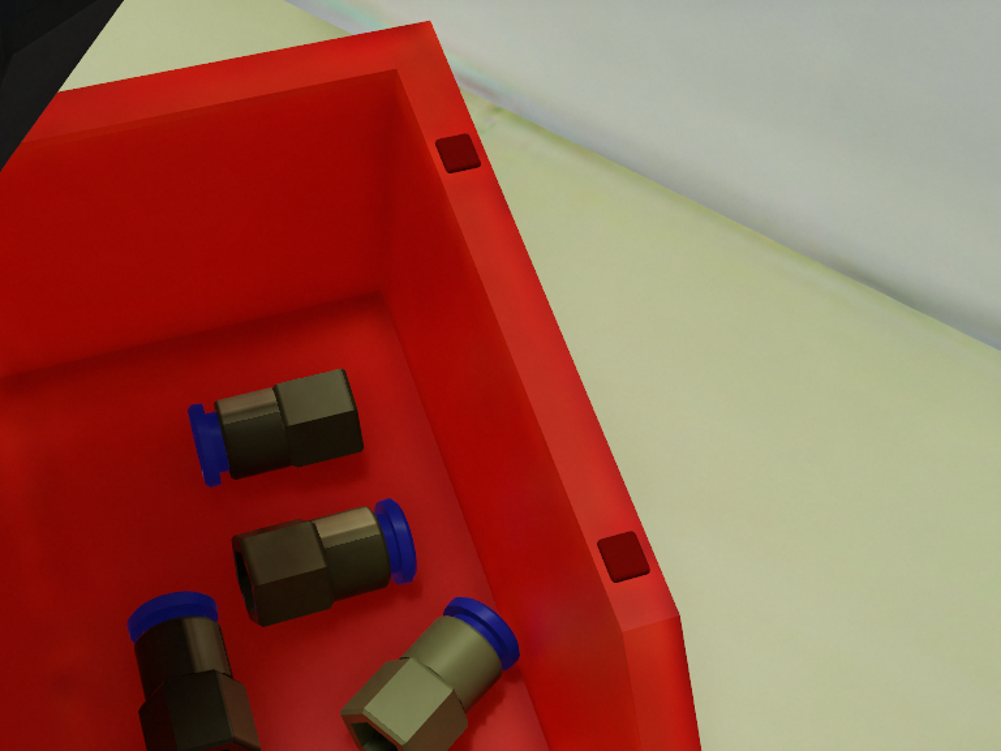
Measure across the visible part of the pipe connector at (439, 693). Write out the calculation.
Physical span ~ 1.5 cm
Opposite edges: (402, 656), (467, 721)
Apparent span = sqrt((467 - 402)**2 + (721 - 656)**2) = 92 px
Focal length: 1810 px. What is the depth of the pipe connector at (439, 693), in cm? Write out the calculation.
Depth = focal length * physical span / apparent span = 1810 * 1.5 / 92 = 29.5 cm
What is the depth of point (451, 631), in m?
0.305
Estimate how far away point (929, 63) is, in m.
0.330
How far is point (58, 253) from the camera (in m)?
0.313
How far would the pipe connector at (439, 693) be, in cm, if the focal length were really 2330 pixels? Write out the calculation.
Depth = focal length * physical span / apparent span = 2330 * 1.5 / 92 = 38.0 cm
